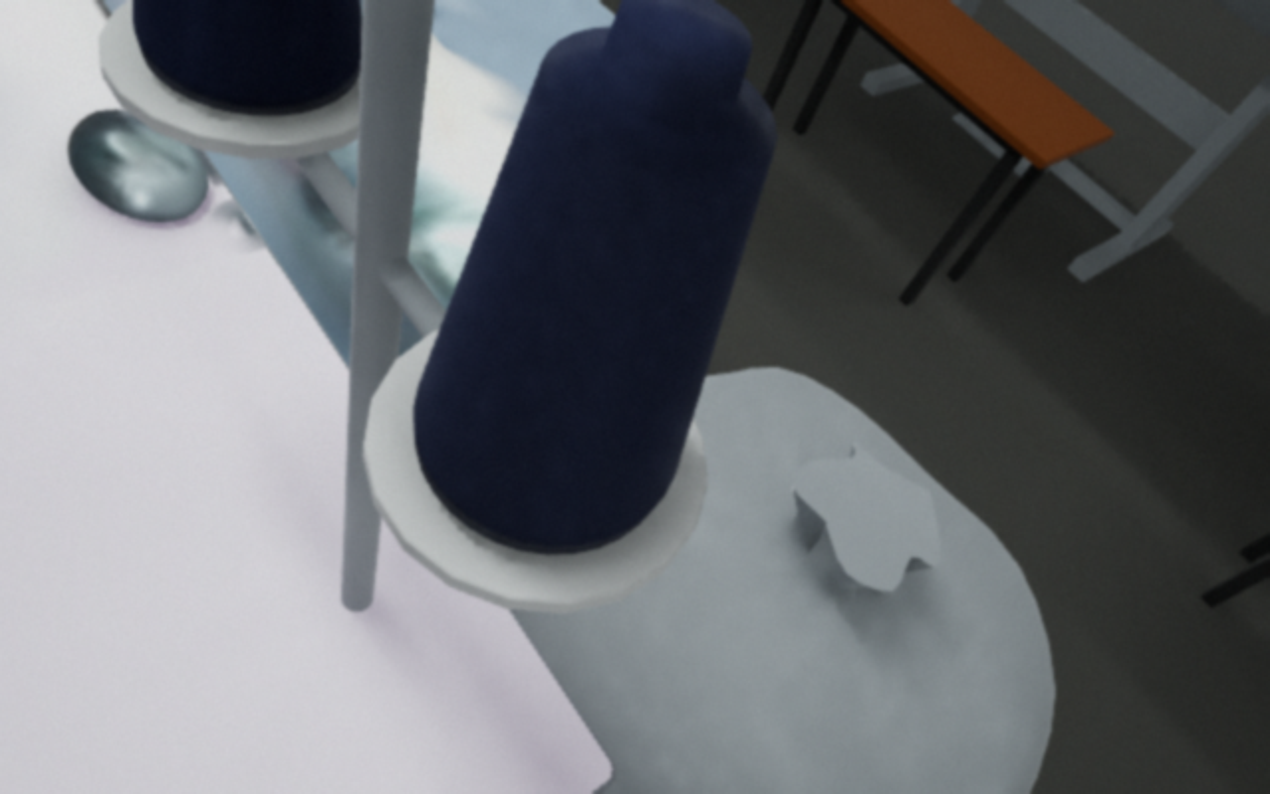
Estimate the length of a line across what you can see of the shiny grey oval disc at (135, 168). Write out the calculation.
Real size ≈ 9.2 cm
Endpoints: (69, 133), (200, 204)
Size in pixels = √((200 - 69)² + (204 - 133)²) = 149 px
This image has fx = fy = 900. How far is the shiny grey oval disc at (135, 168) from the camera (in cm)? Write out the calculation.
Distance = focal length × real size / size in pixels = 900 × 9.2 / 149 = 55.6 cm
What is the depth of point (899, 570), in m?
0.577
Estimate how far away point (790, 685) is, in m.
0.592
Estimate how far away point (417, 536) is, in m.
0.207
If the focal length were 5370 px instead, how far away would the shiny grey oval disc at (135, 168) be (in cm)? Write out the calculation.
Distance = focal length × real size / size in pixels = 5370 × 9.2 / 149 = 331.6 cm
